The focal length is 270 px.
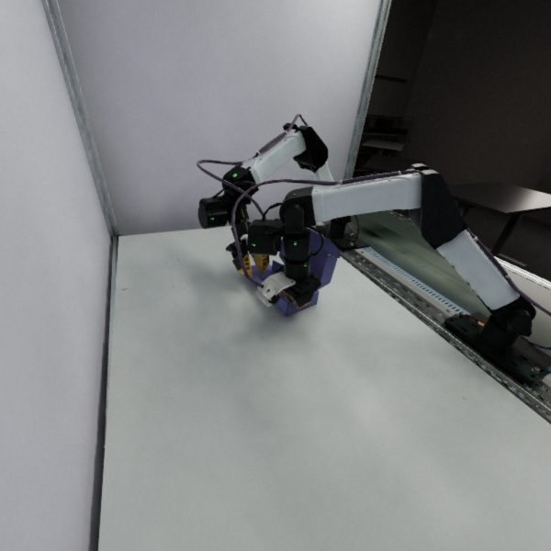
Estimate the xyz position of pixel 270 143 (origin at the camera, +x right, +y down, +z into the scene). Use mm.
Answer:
(-13, -338, 708)

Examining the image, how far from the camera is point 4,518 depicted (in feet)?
0.63

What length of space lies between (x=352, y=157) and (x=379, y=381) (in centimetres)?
105.8

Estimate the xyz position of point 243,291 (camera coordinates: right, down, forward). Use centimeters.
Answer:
(-8.6, 4.6, 73.8)

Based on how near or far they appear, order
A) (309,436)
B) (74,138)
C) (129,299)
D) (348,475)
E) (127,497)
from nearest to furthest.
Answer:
(127,497), (348,475), (309,436), (129,299), (74,138)

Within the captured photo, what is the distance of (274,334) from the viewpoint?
1.993 ft

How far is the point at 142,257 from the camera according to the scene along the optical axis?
2.787ft

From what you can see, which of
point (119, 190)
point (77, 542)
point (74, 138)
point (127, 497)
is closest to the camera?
point (77, 542)

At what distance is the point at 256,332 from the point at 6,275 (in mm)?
428

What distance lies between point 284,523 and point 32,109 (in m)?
0.70

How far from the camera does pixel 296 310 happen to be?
2.203 feet

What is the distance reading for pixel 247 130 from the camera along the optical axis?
1.03 metres

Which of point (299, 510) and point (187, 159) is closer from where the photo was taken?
point (299, 510)

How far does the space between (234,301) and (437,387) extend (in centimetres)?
48.2

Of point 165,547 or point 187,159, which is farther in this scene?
point 187,159

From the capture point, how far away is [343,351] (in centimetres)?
58.0

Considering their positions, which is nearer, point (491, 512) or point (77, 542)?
point (77, 542)

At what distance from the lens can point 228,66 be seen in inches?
35.74

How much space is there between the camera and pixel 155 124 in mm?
903

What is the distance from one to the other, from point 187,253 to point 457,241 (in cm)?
73.6

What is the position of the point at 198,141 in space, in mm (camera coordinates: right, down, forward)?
(-273, -474, 982)

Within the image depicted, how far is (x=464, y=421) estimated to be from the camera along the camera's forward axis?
0.46 metres

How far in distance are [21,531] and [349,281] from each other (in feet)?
2.52
